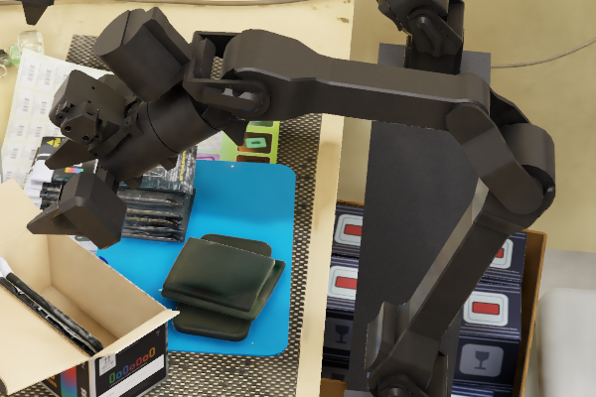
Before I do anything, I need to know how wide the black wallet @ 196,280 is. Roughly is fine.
0.1 meters.
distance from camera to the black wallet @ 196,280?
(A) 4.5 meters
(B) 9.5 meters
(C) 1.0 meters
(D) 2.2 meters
D
